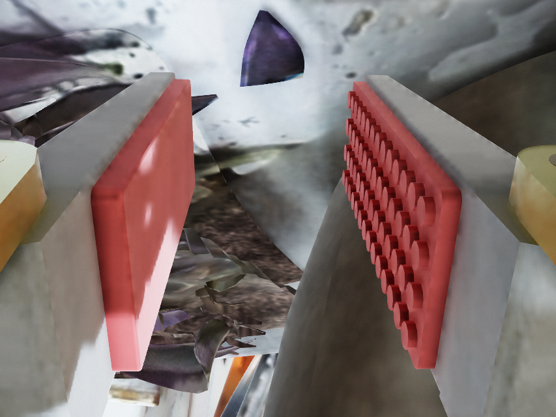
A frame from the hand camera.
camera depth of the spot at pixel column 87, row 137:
6cm.
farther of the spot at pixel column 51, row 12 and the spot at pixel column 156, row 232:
The spot at pixel column 51, row 12.
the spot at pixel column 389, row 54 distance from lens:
14cm.
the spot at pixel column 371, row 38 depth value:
13cm.
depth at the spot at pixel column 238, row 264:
20cm.
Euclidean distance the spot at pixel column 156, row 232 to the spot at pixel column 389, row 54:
9cm.
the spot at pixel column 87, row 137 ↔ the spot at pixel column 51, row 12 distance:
8cm.
